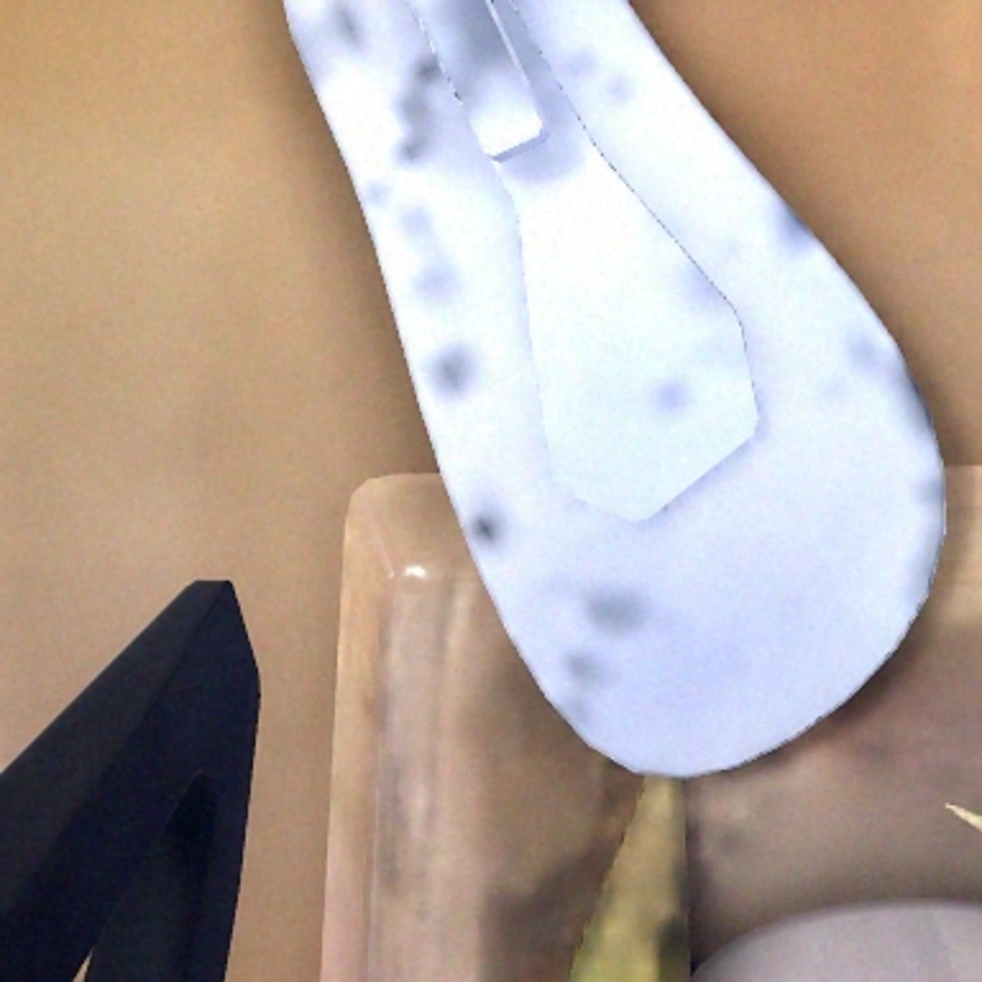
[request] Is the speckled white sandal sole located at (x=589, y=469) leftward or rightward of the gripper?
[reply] Left.
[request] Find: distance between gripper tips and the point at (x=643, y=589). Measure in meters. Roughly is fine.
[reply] About 0.03 meters.
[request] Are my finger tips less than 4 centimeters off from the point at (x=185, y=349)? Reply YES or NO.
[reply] NO.
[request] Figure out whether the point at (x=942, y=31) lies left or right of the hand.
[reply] Right.
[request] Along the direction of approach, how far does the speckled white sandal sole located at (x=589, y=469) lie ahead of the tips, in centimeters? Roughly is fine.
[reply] About 3 centimeters.
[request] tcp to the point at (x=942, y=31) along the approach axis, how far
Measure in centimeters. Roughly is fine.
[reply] About 6 centimeters.
